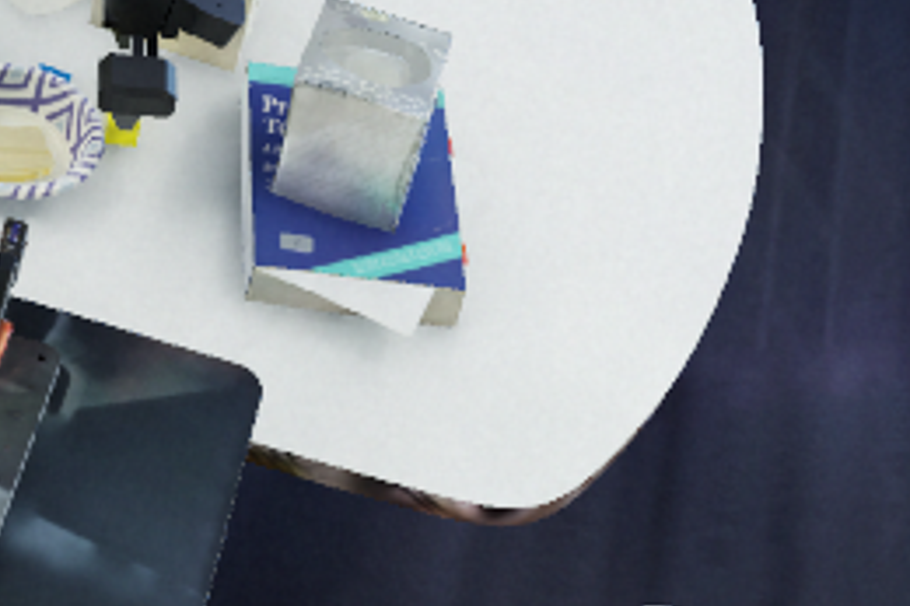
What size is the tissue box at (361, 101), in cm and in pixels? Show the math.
Actual span ≈ 17.0 cm
Edge pixels: (329, 213), (386, 14)
Span in the image = √((386 − 329)² + (213 − 14)²) = 207 px
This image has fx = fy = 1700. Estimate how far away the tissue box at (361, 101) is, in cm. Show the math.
Depth = focal length × actual span / span in the image = 1700 × 17.0 / 207 = 139.6 cm
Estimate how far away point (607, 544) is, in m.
2.308
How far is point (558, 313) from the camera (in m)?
1.490
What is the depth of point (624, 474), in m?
2.387
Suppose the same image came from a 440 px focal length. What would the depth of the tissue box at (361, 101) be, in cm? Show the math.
Depth = focal length × actual span / span in the image = 440 × 17.0 / 207 = 36.1 cm
